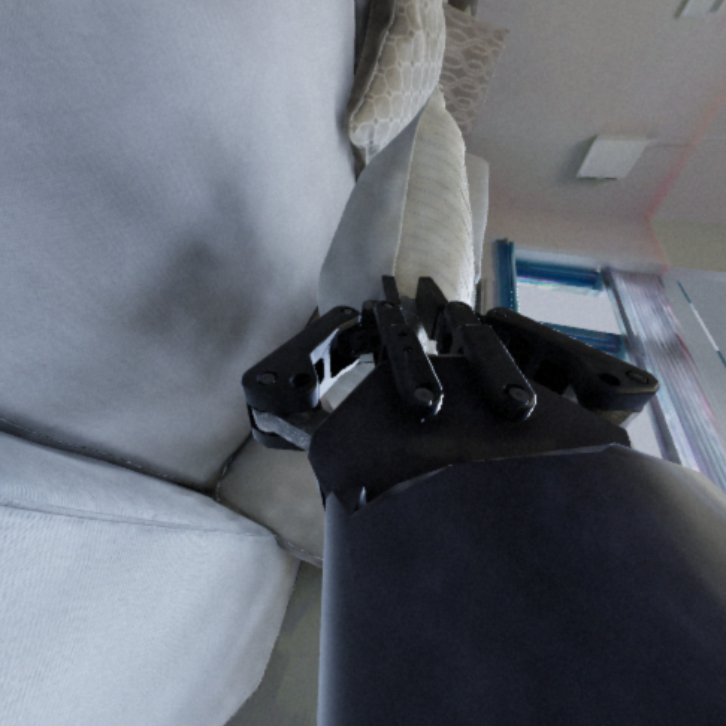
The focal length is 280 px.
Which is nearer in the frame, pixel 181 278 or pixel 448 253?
pixel 448 253

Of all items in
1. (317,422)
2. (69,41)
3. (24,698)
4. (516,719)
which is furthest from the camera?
(24,698)

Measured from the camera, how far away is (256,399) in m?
0.08

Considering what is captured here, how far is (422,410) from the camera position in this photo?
7.1cm

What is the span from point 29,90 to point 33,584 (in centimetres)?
27.5

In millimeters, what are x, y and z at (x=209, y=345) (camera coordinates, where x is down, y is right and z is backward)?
(-33, -195, -350)

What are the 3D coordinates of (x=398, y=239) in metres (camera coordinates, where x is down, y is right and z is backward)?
(-0.093, 0.026, -0.187)

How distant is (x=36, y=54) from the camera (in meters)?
0.13

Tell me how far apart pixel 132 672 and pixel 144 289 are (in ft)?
1.04

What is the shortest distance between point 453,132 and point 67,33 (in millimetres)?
275

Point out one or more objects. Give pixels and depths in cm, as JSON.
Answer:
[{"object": "beige pillow", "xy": [395, 79], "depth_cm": 50.4}]

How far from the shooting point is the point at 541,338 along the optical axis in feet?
0.35

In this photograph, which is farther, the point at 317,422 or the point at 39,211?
the point at 39,211

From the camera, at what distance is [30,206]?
15.5 centimetres

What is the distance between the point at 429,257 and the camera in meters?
0.19

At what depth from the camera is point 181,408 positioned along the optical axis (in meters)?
0.36

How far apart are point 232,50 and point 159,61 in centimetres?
10.0

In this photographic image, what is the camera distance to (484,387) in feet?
0.27
